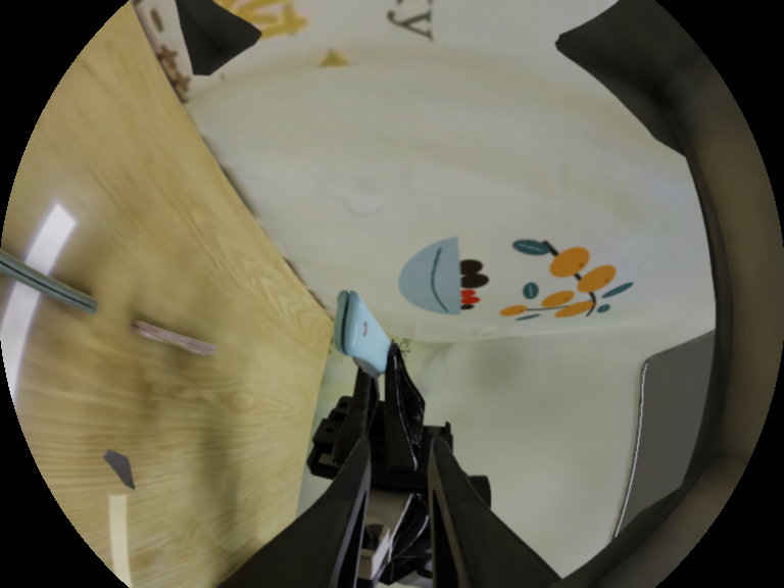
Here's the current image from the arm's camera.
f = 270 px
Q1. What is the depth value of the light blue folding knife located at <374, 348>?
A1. 10.8cm

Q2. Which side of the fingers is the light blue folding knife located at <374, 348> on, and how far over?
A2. 1.2cm to the left

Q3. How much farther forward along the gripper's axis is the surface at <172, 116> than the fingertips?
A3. 8.9cm

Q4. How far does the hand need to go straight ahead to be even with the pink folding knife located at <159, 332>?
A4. 5.0cm

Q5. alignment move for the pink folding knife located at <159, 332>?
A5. 17.2cm to the left / 1.0cm up

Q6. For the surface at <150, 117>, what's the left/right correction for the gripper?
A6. 17.4cm to the left

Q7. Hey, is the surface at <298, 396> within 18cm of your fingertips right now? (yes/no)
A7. No

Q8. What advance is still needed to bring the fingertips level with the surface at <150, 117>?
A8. 6.9cm

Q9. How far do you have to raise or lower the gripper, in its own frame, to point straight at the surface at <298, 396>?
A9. 25.9cm down

